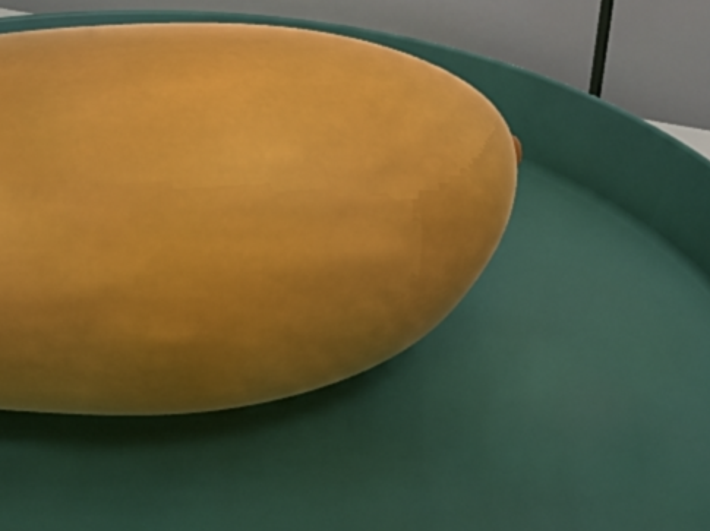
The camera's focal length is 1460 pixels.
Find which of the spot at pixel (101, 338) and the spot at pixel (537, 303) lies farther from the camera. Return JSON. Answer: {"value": "spot at pixel (537, 303)"}
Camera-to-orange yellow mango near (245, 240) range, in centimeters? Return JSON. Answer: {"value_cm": 19.4}
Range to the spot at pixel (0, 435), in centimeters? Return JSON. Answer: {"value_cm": 22.0}
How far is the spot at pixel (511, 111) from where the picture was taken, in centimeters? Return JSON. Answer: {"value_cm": 30.4}
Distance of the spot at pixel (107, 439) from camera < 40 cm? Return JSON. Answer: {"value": true}
